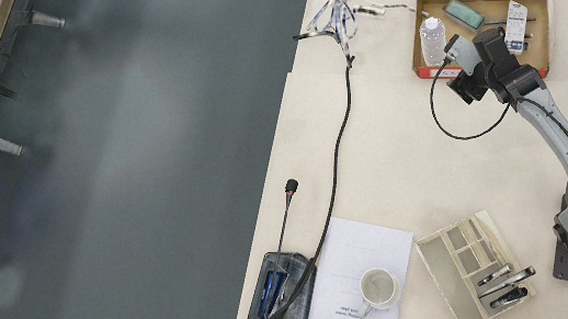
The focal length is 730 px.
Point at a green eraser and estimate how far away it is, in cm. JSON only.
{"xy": [451, 9], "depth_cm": 189.4}
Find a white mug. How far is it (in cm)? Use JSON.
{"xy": [378, 286], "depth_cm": 172.7}
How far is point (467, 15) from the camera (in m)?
1.881
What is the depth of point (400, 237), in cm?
176.1
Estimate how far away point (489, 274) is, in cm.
170.3
